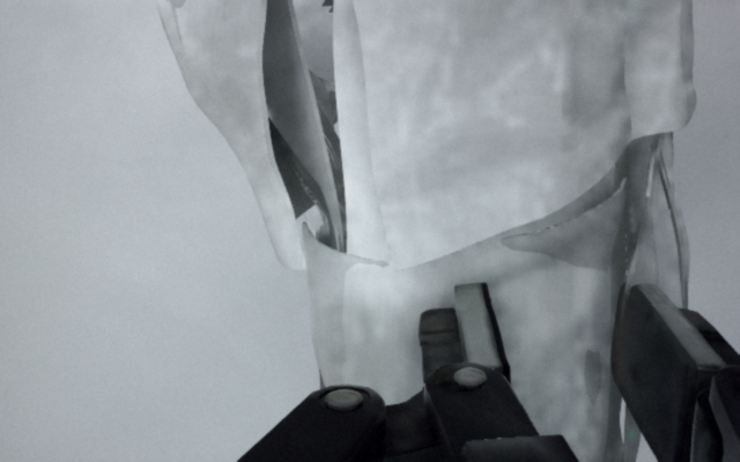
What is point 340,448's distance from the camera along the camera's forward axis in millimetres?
107

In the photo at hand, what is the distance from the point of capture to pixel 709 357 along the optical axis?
132 millimetres

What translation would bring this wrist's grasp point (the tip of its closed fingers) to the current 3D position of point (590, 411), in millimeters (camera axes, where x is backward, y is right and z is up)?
(-9, 11, -19)

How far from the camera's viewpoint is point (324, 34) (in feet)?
0.724

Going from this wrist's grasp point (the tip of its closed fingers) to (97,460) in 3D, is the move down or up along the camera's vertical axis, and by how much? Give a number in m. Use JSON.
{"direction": "down", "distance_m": 0.136}

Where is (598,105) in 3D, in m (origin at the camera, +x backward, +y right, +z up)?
(-0.140, 0.038, 0.021)

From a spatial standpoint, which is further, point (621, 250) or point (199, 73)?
point (621, 250)

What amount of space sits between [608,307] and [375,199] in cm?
5.8

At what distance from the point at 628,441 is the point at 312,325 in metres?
0.070

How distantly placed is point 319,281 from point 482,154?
50 millimetres

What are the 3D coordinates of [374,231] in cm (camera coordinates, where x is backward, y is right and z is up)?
(-15.8, 0.1, 0.0)

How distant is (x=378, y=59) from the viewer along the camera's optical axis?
127 millimetres

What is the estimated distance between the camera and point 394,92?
12.8 cm

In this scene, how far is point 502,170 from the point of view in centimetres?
13.9

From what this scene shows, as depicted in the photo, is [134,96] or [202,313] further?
[202,313]

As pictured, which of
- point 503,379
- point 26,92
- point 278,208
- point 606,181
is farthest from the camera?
point 26,92

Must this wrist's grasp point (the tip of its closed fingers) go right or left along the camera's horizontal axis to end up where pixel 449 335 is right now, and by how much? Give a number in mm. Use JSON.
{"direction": "left", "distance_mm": 21}

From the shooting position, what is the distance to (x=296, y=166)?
18.3 centimetres

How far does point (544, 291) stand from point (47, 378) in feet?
1.526

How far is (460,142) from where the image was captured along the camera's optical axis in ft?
0.436

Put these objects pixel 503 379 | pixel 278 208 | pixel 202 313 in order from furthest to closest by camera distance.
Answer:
pixel 202 313
pixel 278 208
pixel 503 379

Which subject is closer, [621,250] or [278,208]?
[278,208]

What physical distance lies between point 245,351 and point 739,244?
0.317 metres

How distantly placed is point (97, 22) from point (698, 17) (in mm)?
341

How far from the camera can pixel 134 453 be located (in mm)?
571

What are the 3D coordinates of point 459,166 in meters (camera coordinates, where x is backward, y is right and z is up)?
(-0.136, 0.014, 0.010)

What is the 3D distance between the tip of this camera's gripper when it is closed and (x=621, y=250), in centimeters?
2.7
